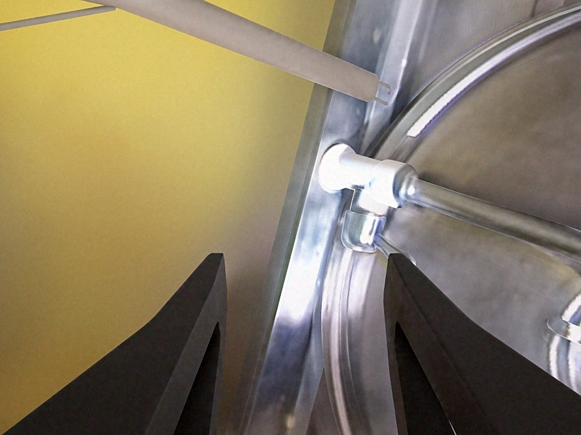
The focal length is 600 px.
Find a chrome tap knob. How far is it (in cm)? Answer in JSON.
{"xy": [366, 230], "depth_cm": 46.1}
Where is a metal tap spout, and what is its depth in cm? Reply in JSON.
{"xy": [476, 210], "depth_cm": 39.3}
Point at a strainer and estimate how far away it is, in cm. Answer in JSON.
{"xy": [220, 21], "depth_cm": 37.2}
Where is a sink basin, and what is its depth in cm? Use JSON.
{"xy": [248, 369], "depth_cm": 50.4}
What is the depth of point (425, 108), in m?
0.48
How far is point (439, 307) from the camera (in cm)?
10.1
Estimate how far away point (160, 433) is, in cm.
7.6
